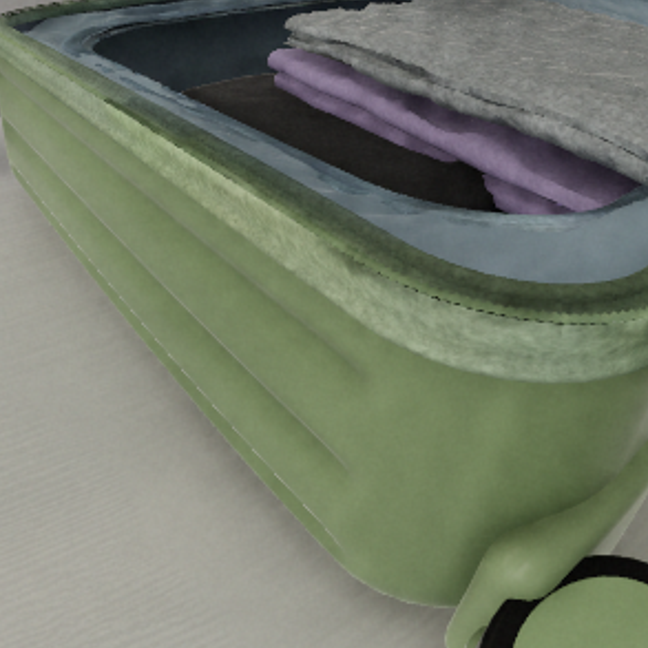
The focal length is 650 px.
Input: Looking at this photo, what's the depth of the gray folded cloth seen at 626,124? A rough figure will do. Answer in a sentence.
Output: It's about 19 cm away.
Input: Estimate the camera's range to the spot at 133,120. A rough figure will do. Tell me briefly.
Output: Maybe 18 cm.
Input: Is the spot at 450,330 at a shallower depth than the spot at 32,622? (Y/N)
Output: Y
